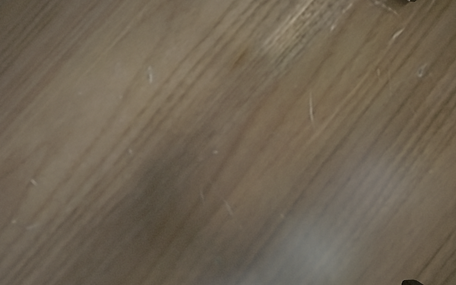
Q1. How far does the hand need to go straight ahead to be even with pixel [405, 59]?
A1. Around 0.159 m to go.

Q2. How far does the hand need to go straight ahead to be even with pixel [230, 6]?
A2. Around 0.180 m to go.

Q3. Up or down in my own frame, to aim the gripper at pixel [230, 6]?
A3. Move the gripper up.

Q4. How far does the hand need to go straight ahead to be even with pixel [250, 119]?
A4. Around 0.143 m to go.

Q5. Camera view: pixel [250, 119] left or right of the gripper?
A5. Right, no doubt.

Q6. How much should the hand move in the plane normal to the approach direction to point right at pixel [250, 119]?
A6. Move 0.018 m right and 0.014 m down.

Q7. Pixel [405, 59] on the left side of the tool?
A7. no

